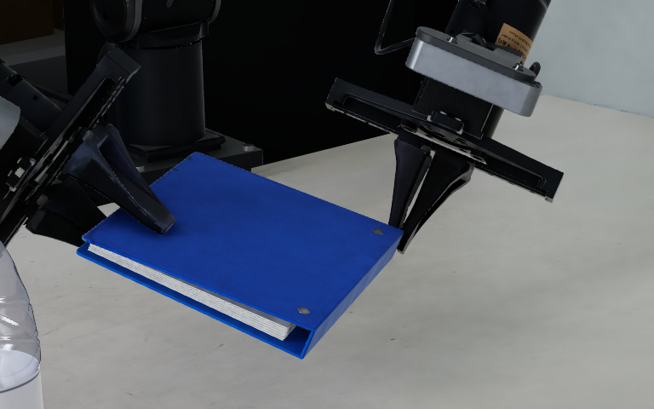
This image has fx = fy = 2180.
spatial distance the blue binder located at (x=259, y=252) to the surface at (x=224, y=364)	0.1 m.
spatial distance the surface at (x=422, y=239) to the surface at (x=109, y=336)	0.3 m.
spatial distance the surface at (x=261, y=303) to the surface at (x=326, y=32)	1.0 m.
spatial distance the surface at (x=542, y=286) to the surface at (x=100, y=152)	0.4 m.
the surface at (x=542, y=286) camera distance	1.5 m.
the blue binder located at (x=259, y=252) depth from viewpoint	1.3 m.
the surface at (x=100, y=152) distance from viewpoint	1.3 m.
the surface at (x=326, y=32) farther than the surface at (x=422, y=239) by	0.6 m.
